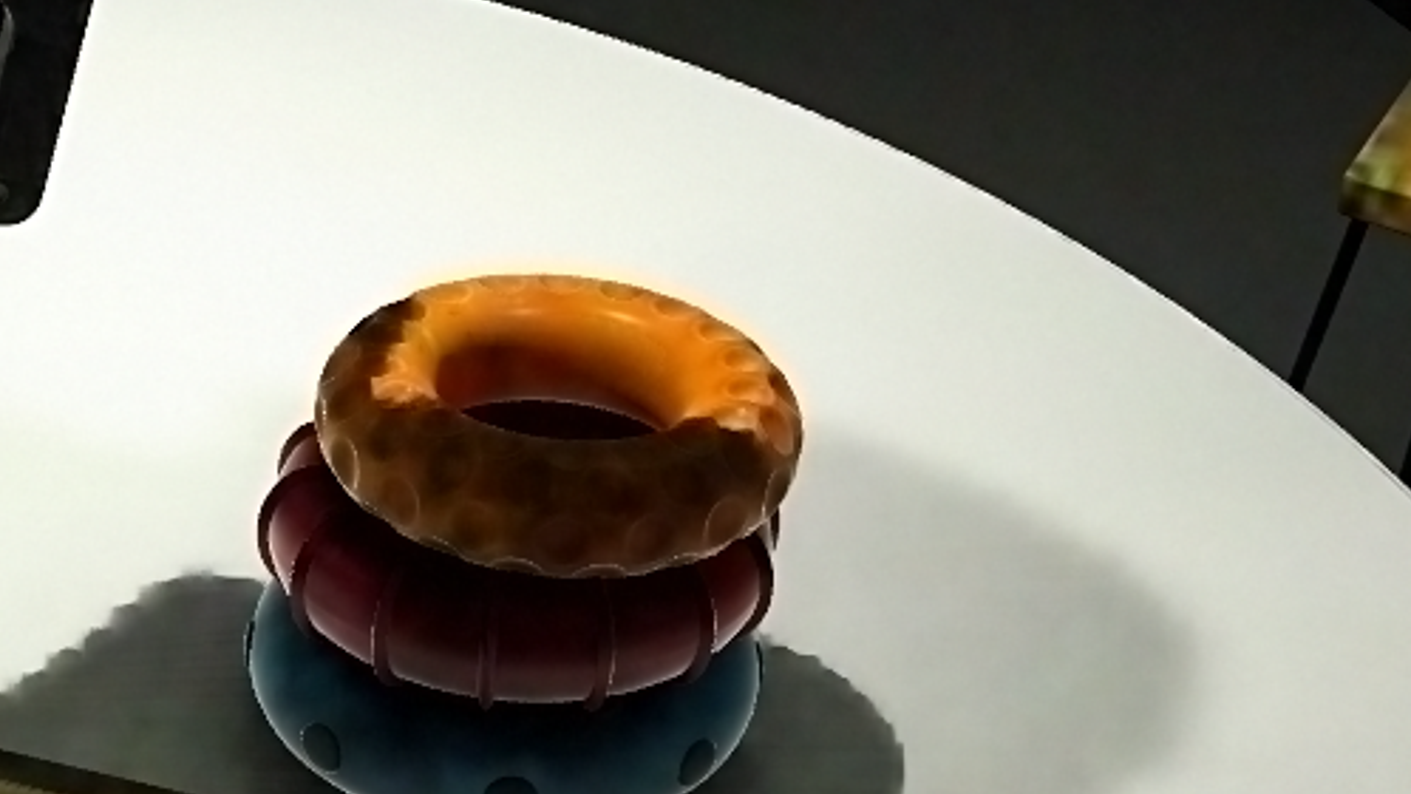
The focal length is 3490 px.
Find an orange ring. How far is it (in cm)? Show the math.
Location: (624, 517)
Endpoints: (317, 391), (798, 459)
Size in pixels = √((798 - 317)² + (459 - 391)²) = 486 px
Real size ≈ 8.7 cm
Distance from the camera = focal length × real size / size in pixels = 3490 × 8.7 / 486 = 62.5 cm
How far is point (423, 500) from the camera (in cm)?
60.7
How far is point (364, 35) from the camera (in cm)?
96.4
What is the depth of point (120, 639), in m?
0.697
